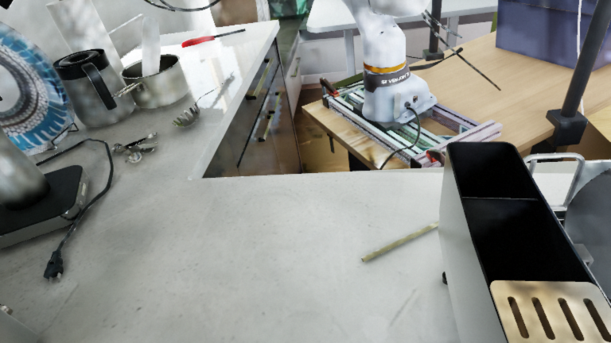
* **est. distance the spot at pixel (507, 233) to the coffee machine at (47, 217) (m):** 0.72
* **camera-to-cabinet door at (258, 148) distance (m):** 1.26
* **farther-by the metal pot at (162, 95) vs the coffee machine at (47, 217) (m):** 0.36
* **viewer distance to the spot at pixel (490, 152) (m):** 0.38
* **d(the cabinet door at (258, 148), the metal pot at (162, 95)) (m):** 0.38
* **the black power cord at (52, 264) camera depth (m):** 0.57
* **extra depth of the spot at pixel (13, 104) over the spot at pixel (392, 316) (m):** 0.46
